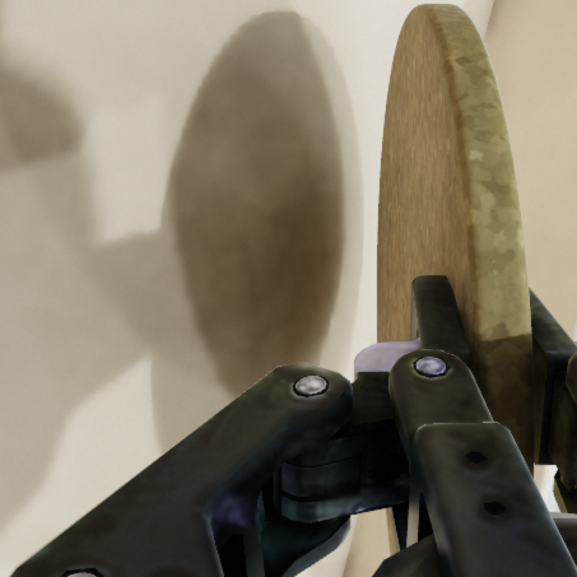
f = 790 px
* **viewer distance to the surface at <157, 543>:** 8.9 centimetres
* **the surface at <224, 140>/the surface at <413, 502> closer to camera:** the surface at <413, 502>
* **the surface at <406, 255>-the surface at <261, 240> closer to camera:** the surface at <406, 255>
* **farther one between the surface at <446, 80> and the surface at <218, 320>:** the surface at <218, 320>
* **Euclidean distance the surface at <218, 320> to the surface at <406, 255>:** 6.8 centimetres
